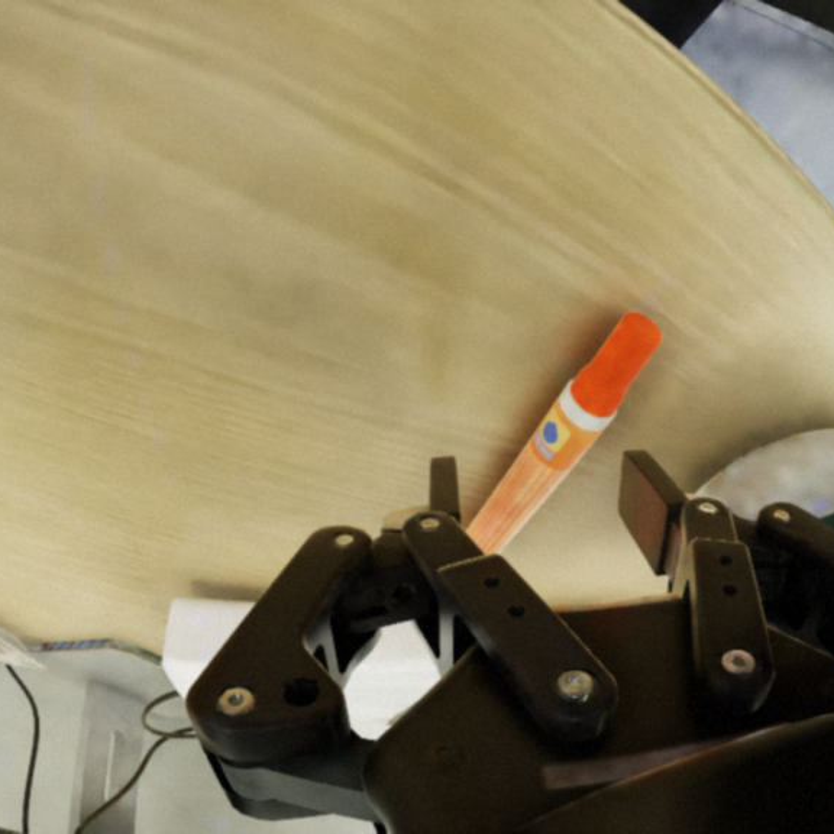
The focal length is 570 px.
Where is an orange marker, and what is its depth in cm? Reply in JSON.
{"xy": [503, 514], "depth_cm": 19.0}
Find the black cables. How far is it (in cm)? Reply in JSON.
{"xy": [112, 802], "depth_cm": 34.6}
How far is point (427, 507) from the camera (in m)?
0.139
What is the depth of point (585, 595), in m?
0.292
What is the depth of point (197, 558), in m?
0.242
